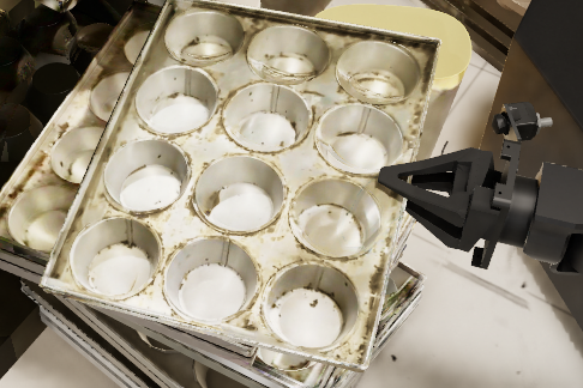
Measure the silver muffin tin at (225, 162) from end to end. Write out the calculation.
Actual span: about 26.8 cm
Opposite edges: (103, 132), (405, 207)
Span in the image = sqrt((405 - 103)^2 + (207 - 132)^2) = 311 px
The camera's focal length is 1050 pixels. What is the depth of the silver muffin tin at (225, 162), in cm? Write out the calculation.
Distance = focal length * actual span / span in the image = 1050 * 26.8 / 311 = 90.5 cm
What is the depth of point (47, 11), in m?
1.273
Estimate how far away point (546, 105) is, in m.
1.095
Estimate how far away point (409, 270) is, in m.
1.137
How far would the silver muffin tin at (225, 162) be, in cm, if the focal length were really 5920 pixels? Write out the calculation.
Distance = focal length * actual span / span in the image = 5920 * 26.8 / 311 = 510.1 cm
